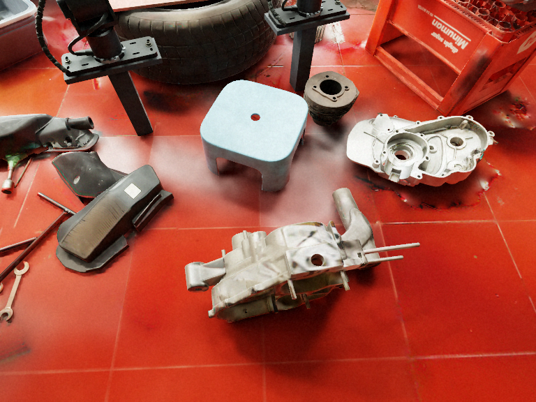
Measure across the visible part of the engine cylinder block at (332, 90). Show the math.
Physical size ~ 14.4 cm
Endpoints: (309, 114), (346, 77)
Size in pixels = sqrt((346 - 309)**2 + (114 - 77)**2) = 52 px
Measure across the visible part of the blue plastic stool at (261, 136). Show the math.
Physical size ~ 24.0 cm
Endpoints: (205, 117), (296, 148)
Size in pixels = sqrt((296 - 205)**2 + (148 - 117)**2) = 96 px
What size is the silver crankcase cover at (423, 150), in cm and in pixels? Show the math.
Physical size ~ 34.6 cm
Endpoints: (346, 149), (484, 151)
Size in pixels = sqrt((484 - 346)**2 + (151 - 149)**2) = 138 px
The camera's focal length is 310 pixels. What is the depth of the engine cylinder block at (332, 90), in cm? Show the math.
Depth = focal length * physical size / size in pixels = 310 * 14.4 / 52 = 85.8 cm
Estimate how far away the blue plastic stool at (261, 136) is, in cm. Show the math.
Depth = focal length * physical size / size in pixels = 310 * 24.0 / 96 = 77.5 cm
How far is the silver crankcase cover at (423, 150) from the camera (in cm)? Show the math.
Depth = focal length * physical size / size in pixels = 310 * 34.6 / 138 = 77.7 cm
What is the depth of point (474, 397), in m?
0.599
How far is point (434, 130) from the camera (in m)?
0.864
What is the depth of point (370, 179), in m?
0.842
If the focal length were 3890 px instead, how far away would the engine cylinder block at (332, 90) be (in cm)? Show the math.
Depth = focal length * physical size / size in pixels = 3890 * 14.4 / 52 = 1077.2 cm
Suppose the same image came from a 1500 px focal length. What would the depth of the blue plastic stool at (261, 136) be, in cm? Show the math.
Depth = focal length * physical size / size in pixels = 1500 * 24.0 / 96 = 375.0 cm
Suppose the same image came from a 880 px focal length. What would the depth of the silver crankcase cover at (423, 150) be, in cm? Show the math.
Depth = focal length * physical size / size in pixels = 880 * 34.6 / 138 = 220.6 cm
